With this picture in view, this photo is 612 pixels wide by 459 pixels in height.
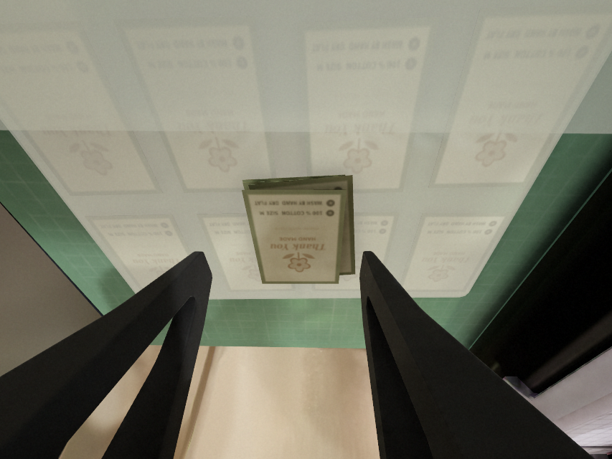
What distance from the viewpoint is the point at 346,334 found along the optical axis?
22.2 cm

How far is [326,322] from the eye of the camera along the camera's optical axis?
21.0 centimetres

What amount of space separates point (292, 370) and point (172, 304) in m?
0.566

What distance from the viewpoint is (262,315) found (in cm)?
20.6

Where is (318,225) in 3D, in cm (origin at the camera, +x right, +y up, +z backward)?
(0.6, 0.2, -13.0)

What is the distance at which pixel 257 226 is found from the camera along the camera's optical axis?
0.131 meters

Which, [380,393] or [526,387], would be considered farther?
[526,387]

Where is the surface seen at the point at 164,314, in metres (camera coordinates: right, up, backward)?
(-0.036, -0.022, -0.073)

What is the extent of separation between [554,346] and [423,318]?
0.490 feet

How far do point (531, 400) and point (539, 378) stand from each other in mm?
17

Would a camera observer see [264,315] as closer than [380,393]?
No

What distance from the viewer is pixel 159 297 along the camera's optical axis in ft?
0.233

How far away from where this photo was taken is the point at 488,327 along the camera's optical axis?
0.637ft

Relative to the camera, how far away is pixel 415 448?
2.81 inches

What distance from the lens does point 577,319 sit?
0.438 feet

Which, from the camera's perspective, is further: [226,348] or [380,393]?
[226,348]

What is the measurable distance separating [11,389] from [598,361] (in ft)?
0.671

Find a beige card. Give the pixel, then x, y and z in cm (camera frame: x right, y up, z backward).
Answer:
(308, 254), at (0.1, -1.3, -14.4)
